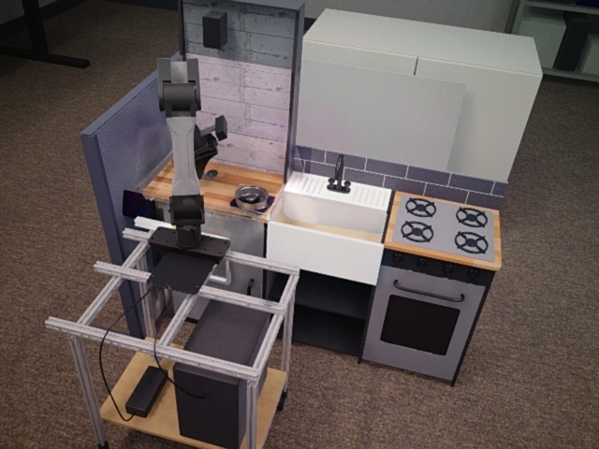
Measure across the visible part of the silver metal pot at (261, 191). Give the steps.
Actual span ≈ 9.1 cm
Edge pixels: (234, 196), (266, 198)
Apparent span = √((266 − 234)² + (198 − 196)²) = 32 px
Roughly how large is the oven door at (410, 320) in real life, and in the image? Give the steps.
Actual span ≈ 28.5 cm
Edge pixels: (371, 312), (468, 333)
Apparent span = √((468 − 371)² + (333 − 312)²) = 99 px
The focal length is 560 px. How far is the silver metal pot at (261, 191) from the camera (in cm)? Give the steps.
Depth = focal length × actual span / apparent span = 560 × 9.1 / 32 = 159.2 cm
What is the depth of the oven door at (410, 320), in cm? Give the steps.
Depth = focal length × actual span / apparent span = 560 × 28.5 / 99 = 161.2 cm
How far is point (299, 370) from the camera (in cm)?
178.3
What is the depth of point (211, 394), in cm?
125.2
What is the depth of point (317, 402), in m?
1.692
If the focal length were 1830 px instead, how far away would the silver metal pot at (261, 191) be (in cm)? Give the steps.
Depth = focal length × actual span / apparent span = 1830 × 9.1 / 32 = 520.4 cm
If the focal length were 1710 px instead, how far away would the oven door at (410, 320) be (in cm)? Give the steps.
Depth = focal length × actual span / apparent span = 1710 × 28.5 / 99 = 492.3 cm
